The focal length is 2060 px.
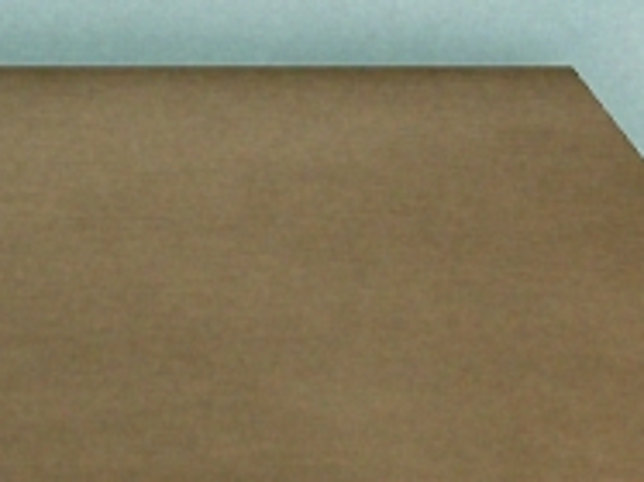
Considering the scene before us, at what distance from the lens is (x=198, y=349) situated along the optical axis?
13.6 cm

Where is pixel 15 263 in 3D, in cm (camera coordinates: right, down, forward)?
(-2.2, 0.2, 14.8)

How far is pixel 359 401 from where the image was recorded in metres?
0.13

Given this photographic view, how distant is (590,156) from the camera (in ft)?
0.58

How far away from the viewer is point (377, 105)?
0.610 ft

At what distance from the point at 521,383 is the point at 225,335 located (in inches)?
0.78

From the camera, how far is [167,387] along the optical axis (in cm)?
13.1

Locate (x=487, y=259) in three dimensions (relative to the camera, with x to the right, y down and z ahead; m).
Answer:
(0.012, 0.001, 0.153)

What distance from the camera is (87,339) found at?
13.7 cm

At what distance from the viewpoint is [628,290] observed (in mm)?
149

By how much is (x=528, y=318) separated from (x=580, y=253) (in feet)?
0.04

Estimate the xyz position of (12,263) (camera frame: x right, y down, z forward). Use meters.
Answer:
(-0.022, 0.002, 0.148)

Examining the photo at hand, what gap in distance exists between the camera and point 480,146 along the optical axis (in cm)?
17.7

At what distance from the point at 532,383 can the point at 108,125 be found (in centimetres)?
5.7

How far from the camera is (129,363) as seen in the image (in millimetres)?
134

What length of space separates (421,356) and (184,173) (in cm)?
3.7
